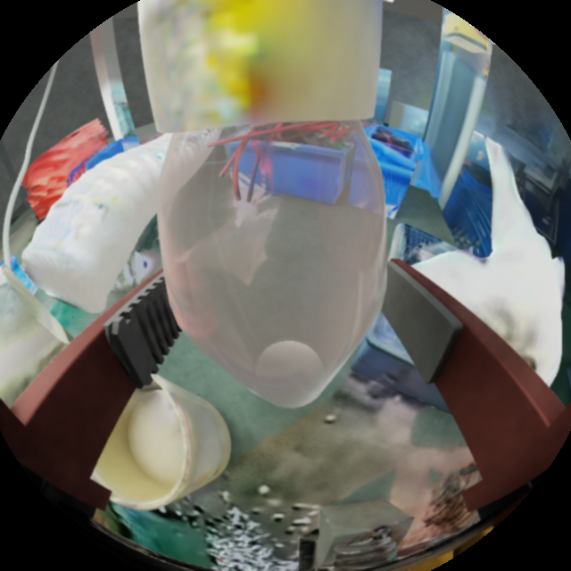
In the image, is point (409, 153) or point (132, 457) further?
point (409, 153)

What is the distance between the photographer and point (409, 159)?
194 mm

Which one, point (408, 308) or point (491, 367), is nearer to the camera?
point (491, 367)

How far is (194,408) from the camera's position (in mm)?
93

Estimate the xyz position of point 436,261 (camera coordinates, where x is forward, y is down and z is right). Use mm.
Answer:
(102, -13, 84)

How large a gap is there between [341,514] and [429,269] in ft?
0.506

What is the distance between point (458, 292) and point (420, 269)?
2.6cm

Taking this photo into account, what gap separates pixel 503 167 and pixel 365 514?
209 millimetres

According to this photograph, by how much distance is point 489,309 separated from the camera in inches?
2.83

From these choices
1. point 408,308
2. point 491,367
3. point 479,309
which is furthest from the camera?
point 479,309

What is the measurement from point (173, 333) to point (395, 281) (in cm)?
7.2

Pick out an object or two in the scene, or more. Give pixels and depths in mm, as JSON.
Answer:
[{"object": "translucent plastic bottle", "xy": [245, 227], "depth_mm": 22}]

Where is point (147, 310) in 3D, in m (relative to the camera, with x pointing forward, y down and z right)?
(0.049, 0.007, -0.036)

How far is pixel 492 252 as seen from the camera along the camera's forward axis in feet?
0.261

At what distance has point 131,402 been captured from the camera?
0.107m

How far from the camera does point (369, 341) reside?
9.4 centimetres

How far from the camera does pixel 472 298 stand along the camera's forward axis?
0.085 metres

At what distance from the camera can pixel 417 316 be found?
50 mm
